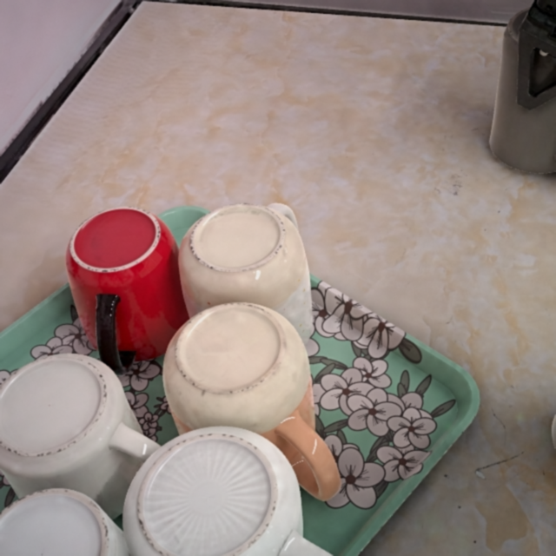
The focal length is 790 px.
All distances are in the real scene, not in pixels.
The distance of the spot at pixel (418, 70) from the spot at pixel (176, 435) is about 46 centimetres.
The spot at pixel (334, 268) sits 63 centimetres from the camera.
The distance between the lens and the spot at pixel (176, 435) is 54 centimetres.
Between the spot at pixel (418, 70) and the spot at pixel (373, 272), the one more in the foreground is the spot at pixel (373, 272).
Between the spot at pixel (133, 440) and the spot at pixel (486, 121), the one that comes first in depth is the spot at pixel (133, 440).
Along the camera's viewing axis, the spot at pixel (43, 543) is 39 centimetres out.
